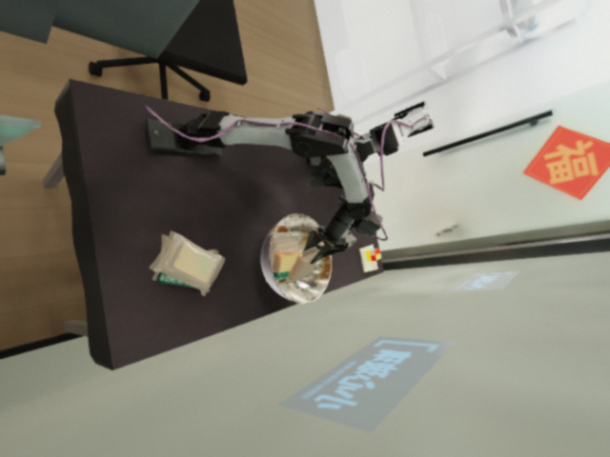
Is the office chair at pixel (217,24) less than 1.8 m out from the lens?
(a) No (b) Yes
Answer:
(b)
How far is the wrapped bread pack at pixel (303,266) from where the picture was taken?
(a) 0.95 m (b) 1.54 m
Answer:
(a)
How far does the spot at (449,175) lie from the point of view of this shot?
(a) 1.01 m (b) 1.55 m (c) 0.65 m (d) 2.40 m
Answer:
(d)
